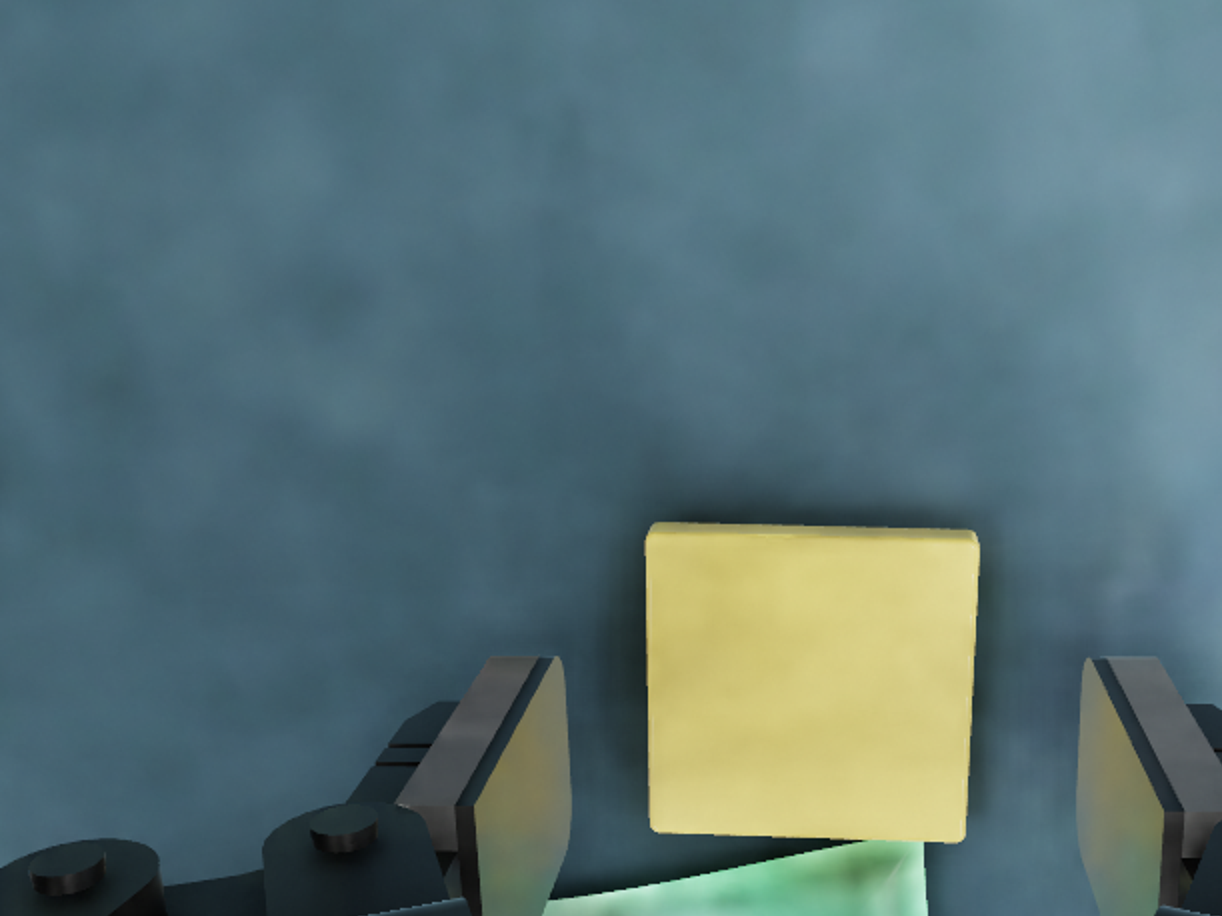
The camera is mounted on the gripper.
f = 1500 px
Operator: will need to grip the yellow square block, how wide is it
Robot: About 1.4 inches.
